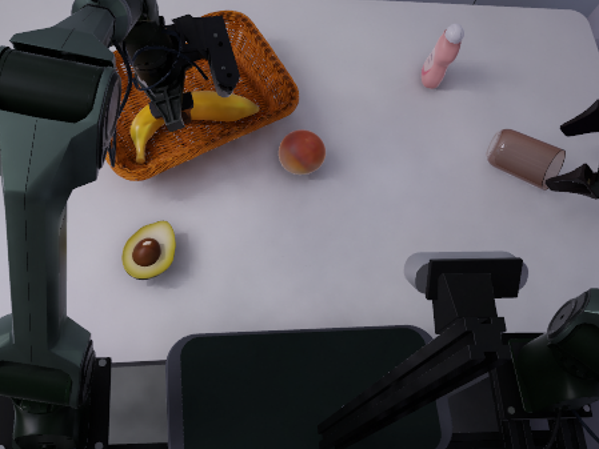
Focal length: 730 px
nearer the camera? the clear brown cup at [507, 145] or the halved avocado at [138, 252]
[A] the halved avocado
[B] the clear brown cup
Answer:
[A]
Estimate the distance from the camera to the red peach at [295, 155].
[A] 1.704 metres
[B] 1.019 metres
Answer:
[B]
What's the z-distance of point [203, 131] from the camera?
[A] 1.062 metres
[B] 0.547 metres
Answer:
[A]
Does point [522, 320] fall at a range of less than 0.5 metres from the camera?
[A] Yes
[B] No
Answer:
[B]
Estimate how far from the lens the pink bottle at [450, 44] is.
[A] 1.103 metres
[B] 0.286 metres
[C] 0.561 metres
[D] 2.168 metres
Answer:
[A]
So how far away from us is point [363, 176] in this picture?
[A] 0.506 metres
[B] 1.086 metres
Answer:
[B]
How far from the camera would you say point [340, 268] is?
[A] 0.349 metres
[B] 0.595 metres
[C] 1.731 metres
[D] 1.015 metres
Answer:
[D]
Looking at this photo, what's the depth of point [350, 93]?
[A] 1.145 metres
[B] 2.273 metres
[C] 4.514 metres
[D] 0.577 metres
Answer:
[A]
